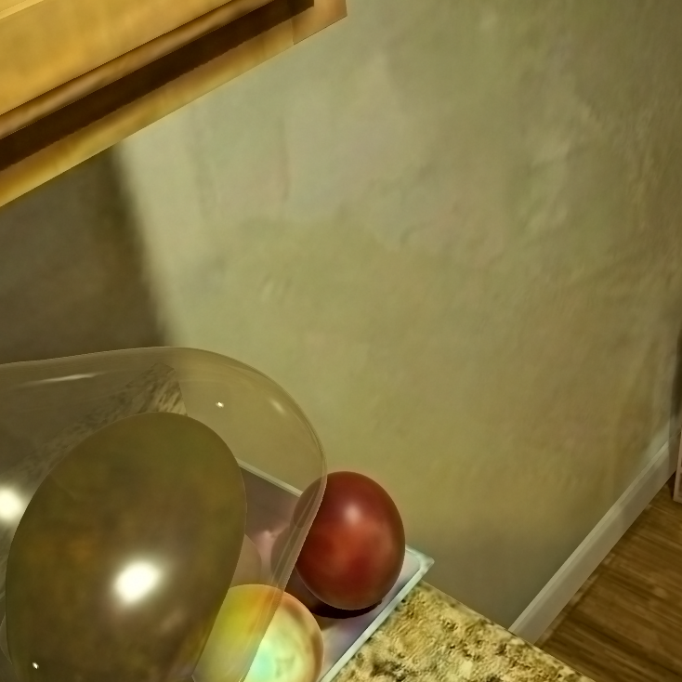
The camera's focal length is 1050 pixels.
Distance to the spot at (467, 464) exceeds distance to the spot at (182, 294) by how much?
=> ~528 mm.
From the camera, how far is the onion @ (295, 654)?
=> ~688 mm.
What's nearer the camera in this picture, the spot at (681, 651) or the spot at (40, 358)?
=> The spot at (40, 358).
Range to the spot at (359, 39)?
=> ~983 mm.
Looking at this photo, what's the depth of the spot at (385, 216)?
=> ~1106 mm.
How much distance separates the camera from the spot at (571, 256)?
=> ~1476 mm.
